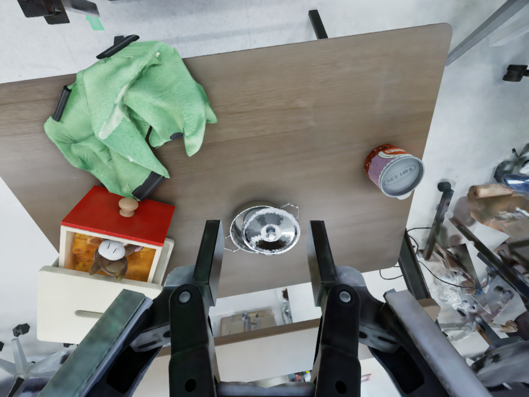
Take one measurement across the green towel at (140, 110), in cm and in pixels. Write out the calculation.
Actual span: about 18.8 cm
Edge pixels: (75, 166), (188, 69)
Apparent span = sqrt((188 - 75)^2 + (166 - 69)^2) = 149 px
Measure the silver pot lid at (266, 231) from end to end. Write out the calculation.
Actual span: about 9.7 cm
Edge pixels: (241, 231), (300, 231)
Apparent span = 300 - 241 = 59 px
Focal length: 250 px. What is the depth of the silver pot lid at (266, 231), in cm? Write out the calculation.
Depth = focal length * actual span / apparent span = 250 * 9.7 / 59 = 41.1 cm
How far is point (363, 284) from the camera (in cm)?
10.5
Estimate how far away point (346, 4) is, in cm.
88.1
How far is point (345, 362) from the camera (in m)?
0.075
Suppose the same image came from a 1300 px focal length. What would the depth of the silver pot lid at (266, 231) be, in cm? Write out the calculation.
Depth = focal length * actual span / apparent span = 1300 * 9.7 / 59 = 213.7 cm
